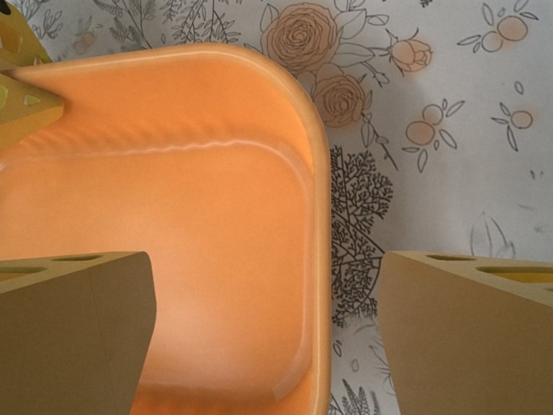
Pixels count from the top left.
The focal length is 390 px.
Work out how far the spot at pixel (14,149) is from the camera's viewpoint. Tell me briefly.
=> Roughly 9.3 inches.
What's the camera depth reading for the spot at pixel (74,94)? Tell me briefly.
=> 6.9 inches from the camera.
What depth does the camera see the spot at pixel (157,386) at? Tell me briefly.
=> Depth: 7.8 inches.
